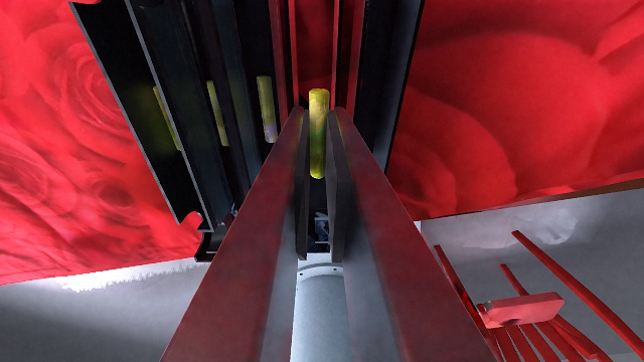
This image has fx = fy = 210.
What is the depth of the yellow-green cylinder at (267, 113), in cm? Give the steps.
Real span ≈ 3.7 cm
Opposite edges: (263, 75), (271, 142)
Span in pixels = √((271 − 263)² + (142 − 75)²) = 67 px
Depth = focal length × real span ÷ span in pixels = 210 × 3.7 ÷ 67 = 11.6 cm
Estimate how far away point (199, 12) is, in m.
0.080
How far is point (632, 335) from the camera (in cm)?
62.9
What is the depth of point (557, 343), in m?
0.800
